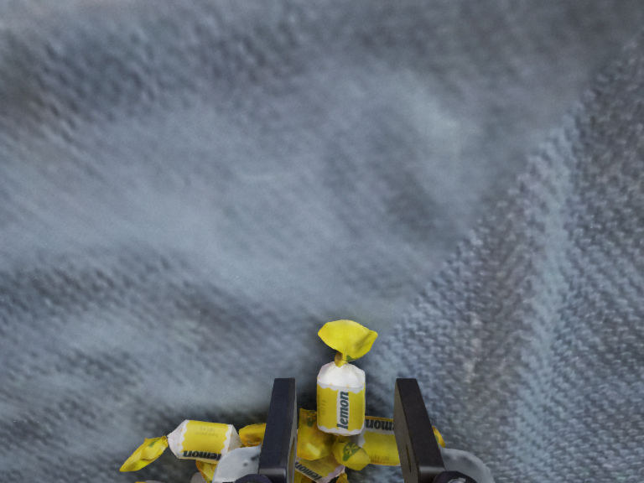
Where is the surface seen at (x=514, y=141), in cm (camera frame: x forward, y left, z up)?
(11.3, -5.7, 3.0)

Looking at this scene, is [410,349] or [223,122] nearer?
[223,122]

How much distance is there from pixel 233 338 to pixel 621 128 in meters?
0.137

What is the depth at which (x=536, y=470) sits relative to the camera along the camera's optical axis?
0.506 feet

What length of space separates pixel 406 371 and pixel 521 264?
0.179 ft

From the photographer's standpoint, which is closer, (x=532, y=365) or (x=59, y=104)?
(x=59, y=104)

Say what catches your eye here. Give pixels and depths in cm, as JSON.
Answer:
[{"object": "sweet", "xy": [334, 416], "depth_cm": 12.7}]

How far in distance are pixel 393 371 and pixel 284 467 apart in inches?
2.21

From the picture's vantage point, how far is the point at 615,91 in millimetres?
106

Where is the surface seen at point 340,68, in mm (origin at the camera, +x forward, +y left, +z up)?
(107, -5, 48)

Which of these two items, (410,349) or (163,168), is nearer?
(163,168)

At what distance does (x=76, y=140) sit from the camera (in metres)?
0.114

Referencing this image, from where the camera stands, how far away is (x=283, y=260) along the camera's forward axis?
12.6 centimetres

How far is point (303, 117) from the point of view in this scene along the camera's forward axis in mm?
113

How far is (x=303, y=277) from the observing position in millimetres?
128

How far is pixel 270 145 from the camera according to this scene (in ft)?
0.378

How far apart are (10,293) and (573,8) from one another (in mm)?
189

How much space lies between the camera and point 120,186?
119 mm
